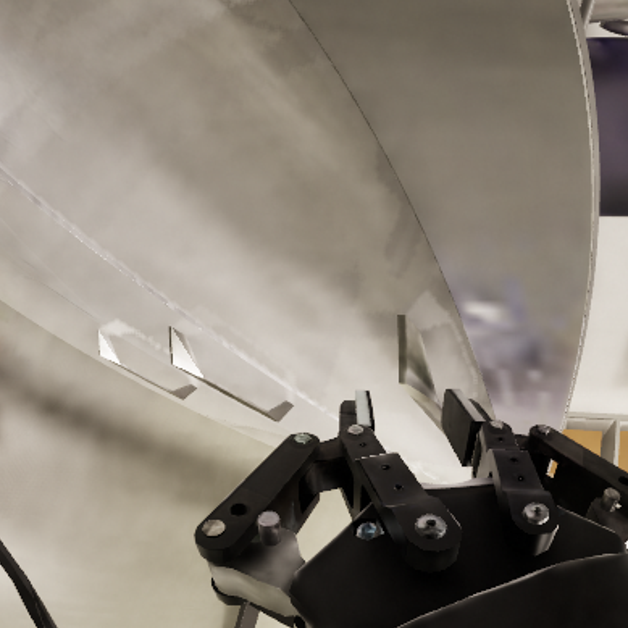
**Looking at this photo, what's the depth of the spot at (47, 117)? Answer in metres. Number only.**
0.100

**Which is further off, the spot at (205, 268) or the spot at (388, 540)?**
spot at (205, 268)

**The spot at (25, 567) or the spot at (165, 438), which one's closer?**
spot at (25, 567)

